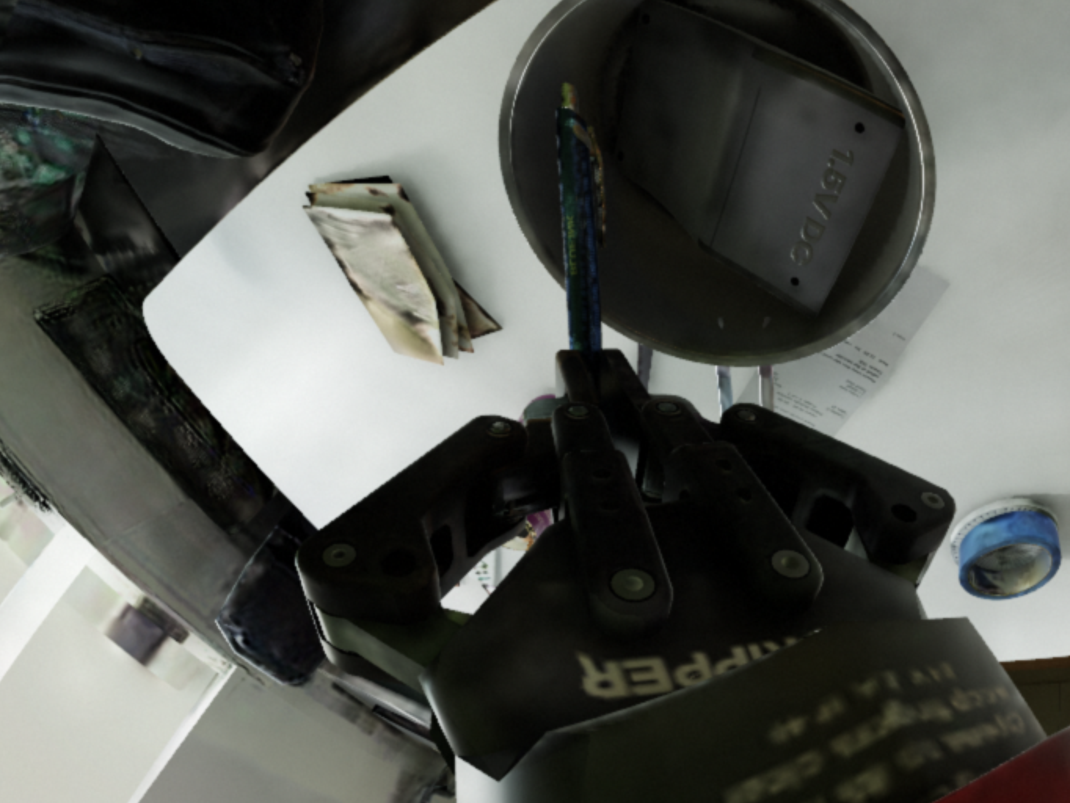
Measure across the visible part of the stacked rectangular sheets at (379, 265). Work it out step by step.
True size ~ 15.1 cm
Endpoints: (344, 208), (441, 365)
Size in pixels = sqrt((441 - 344)**2 + (365 - 208)**2) = 185 px
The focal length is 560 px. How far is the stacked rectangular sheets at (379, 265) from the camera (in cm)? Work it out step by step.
Distance from the camera = focal length * true size / size in pixels = 560 * 15.1 / 185 = 45.7 cm
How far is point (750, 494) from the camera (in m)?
0.088
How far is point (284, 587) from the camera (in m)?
1.387
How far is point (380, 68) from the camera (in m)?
0.567
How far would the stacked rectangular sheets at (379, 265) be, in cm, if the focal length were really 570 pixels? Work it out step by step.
Distance from the camera = focal length * true size / size in pixels = 570 * 15.1 / 185 = 46.5 cm
